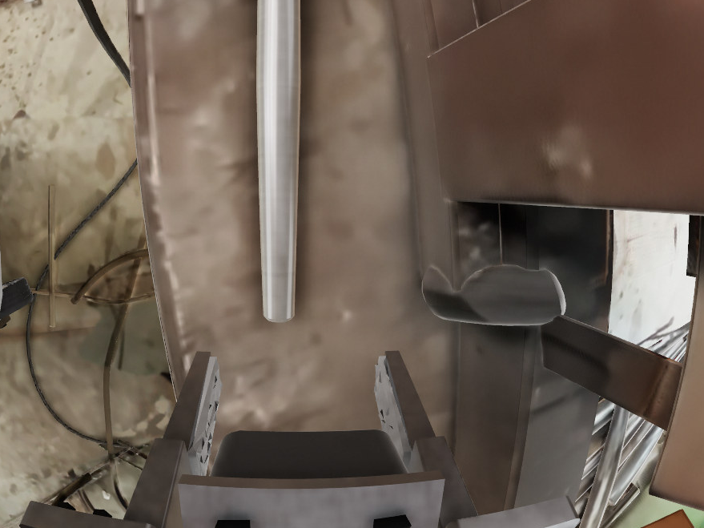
larger camera distance the silver metal rod at (279,104) or the black grinder power cord at (102,34): the black grinder power cord
how much farther the spot at (507,233) is than the spot at (465,153): 24 mm
the spot at (248,305) vs the spot at (87,110) nearer camera: the spot at (248,305)
depth reading for the spot at (254,346): 163 mm
the spot at (383,130) depth (from camera): 168 mm
the spot at (318,6) range from camera: 149 mm
